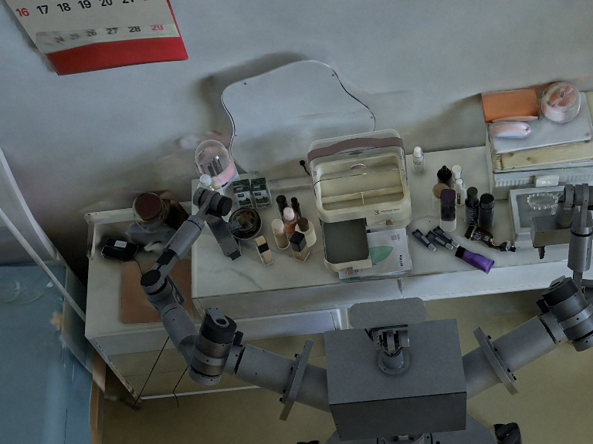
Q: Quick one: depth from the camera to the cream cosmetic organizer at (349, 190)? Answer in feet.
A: 9.3
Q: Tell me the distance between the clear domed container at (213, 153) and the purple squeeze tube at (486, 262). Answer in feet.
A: 2.7
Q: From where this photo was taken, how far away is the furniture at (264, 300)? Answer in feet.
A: 9.5
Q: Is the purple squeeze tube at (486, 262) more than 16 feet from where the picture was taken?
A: No.
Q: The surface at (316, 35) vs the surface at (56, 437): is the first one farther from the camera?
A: No.
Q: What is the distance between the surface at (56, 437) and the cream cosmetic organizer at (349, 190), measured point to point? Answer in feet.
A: 3.7
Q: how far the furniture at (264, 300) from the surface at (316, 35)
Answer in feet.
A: 2.6
